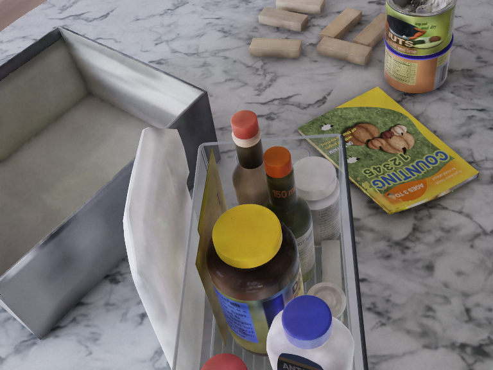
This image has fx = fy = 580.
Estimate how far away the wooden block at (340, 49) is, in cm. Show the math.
True size ≈ 7.8 cm
Edges: (318, 44), (370, 57)
Apparent size = √((370 - 318)² + (57 - 44)²) = 54 px
Depth = focal length · true size / apparent size = 580 · 7.8 / 54 = 83.8 cm
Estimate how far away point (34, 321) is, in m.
0.600
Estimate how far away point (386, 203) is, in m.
0.643
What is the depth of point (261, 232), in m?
0.471
